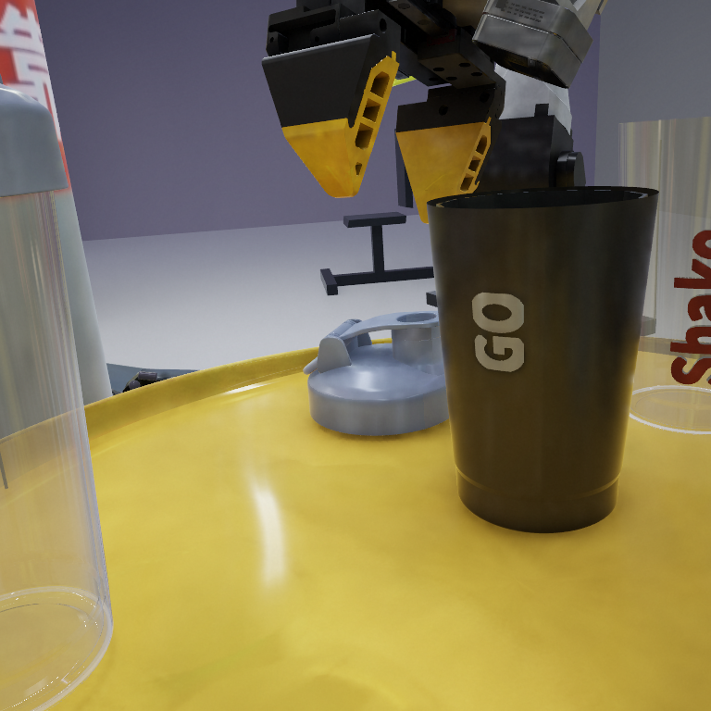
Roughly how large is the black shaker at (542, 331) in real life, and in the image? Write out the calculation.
Physical span ~ 15.0 cm
Endpoints: (542, 188), (542, 533)
Apparent span = 533 - 188 = 345 px
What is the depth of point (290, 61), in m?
0.300
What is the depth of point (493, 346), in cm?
24.9
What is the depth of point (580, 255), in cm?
22.9
